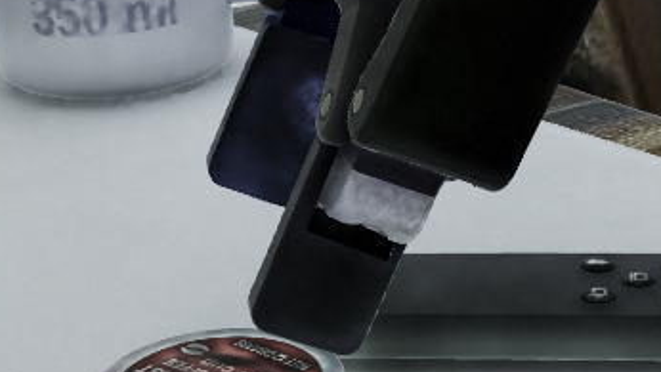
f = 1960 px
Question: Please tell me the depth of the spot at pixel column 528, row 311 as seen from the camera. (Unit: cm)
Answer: Approximately 48.4 centimeters

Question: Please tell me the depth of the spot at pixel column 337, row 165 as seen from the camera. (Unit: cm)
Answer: Approximately 33.7 centimeters

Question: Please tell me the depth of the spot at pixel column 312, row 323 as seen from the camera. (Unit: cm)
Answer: Approximately 35.0 centimeters

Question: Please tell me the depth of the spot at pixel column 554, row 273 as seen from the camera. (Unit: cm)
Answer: Approximately 50.4 centimeters

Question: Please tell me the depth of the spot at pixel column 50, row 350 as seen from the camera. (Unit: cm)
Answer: Approximately 51.5 centimeters

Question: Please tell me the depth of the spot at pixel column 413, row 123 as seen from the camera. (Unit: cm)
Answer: Approximately 31.1 centimeters

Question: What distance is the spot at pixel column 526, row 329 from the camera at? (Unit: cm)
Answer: Approximately 48.4 centimeters

